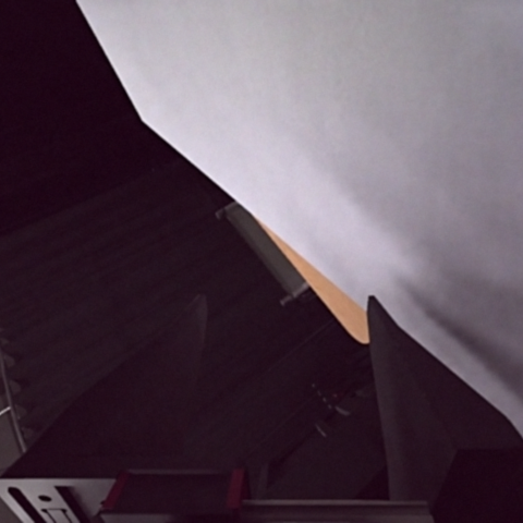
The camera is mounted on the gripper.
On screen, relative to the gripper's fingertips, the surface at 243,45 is higher.
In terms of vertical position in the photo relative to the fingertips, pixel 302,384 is further down.
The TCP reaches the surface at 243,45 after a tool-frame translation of 23 mm left, 135 mm up and 56 mm forward.
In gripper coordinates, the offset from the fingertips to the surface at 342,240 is 34 mm right, 31 mm up and 37 mm forward.
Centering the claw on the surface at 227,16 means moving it 32 mm left and 148 mm up.
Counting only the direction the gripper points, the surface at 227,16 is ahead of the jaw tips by 60 mm.
